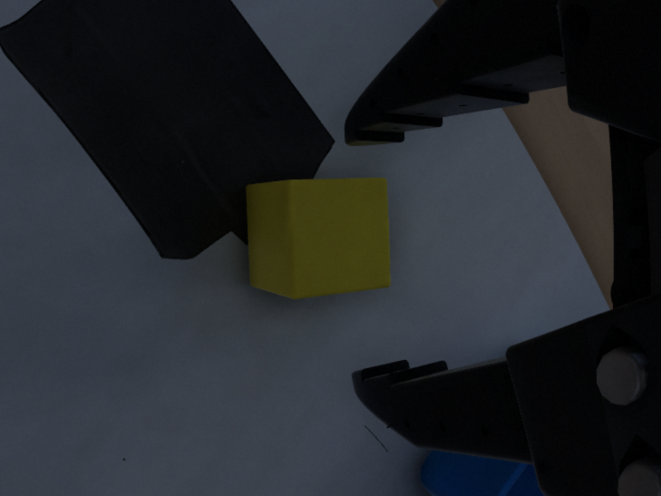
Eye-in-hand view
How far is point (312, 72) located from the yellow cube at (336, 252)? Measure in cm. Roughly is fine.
That's roughly 5 cm.
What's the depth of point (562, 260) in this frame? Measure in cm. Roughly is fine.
Around 20 cm.
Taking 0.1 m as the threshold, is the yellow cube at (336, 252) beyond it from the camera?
Yes
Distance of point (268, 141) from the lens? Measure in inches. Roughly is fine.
Maybe 6 in.
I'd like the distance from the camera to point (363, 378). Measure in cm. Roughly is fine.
Looks like 11 cm.
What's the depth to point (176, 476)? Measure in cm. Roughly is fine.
Depth: 14 cm.
